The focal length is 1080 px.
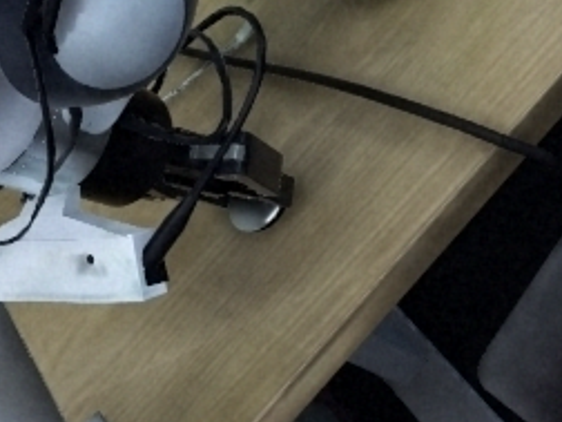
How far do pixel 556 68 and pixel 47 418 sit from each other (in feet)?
1.607

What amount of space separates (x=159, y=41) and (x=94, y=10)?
35mm

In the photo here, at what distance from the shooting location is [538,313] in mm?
606

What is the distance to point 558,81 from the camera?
658 millimetres

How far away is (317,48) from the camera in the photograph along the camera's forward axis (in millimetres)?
792

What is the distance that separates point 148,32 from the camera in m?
0.460

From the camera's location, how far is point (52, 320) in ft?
2.818

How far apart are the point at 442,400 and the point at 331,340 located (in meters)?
0.788

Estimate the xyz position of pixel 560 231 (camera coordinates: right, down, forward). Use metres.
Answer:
(0.385, 0.028, 1.469)

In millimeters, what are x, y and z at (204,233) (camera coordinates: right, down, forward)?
(-56, 16, 793)

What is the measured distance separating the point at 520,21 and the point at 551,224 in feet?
2.739

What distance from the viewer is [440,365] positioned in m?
1.461

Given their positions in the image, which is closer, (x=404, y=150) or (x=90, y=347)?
(x=404, y=150)

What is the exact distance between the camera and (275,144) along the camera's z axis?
78.2cm

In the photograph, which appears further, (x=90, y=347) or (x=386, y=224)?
(x=90, y=347)

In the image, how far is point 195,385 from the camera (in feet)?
2.444

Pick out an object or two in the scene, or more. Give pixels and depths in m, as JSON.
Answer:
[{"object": "black power cable", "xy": [462, 123], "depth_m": 0.662}]
